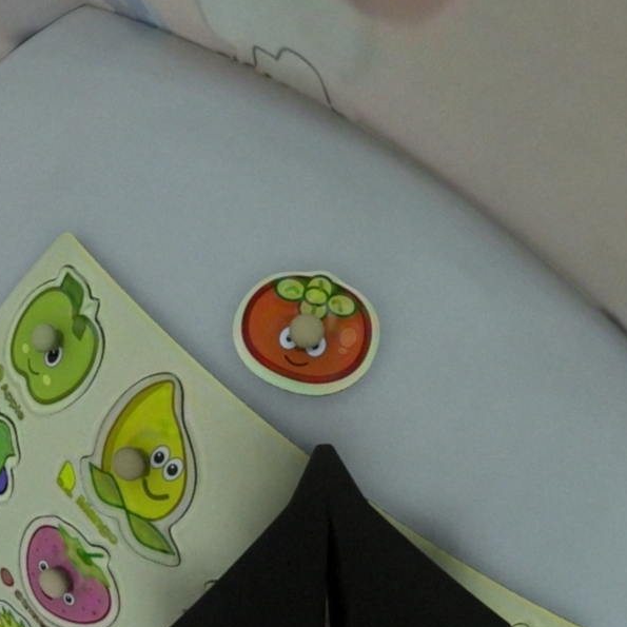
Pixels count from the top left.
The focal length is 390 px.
(1) How far from the camera would you say the green apple located at (62, 347) is (m)?
Solution: In camera coordinates, the green apple located at (62, 347) has a depth of 0.136 meters.
(2) whether the spot at pixel (522, 41) is farther from the viewer than the wooden fruit puzzle board located at (260, 478)
Solution: no
(3) Say the depth of the spot at pixel (569, 468). Use m.
Solution: Relative to the camera, the spot at pixel (569, 468) sits at a depth of 0.121 meters.
